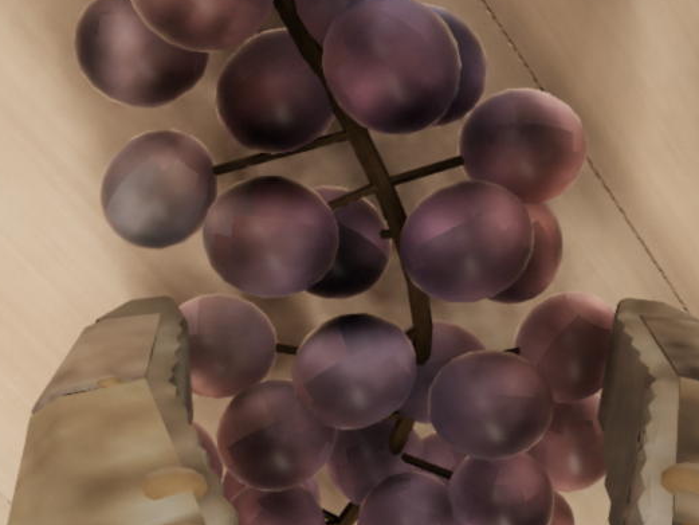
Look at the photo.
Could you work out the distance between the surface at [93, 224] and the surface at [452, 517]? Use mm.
92
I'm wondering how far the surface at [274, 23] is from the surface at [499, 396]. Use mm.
81
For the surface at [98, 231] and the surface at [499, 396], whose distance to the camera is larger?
surface at [98, 231]
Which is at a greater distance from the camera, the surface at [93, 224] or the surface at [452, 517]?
surface at [93, 224]
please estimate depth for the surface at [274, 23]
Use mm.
207
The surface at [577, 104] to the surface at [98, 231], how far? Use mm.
97
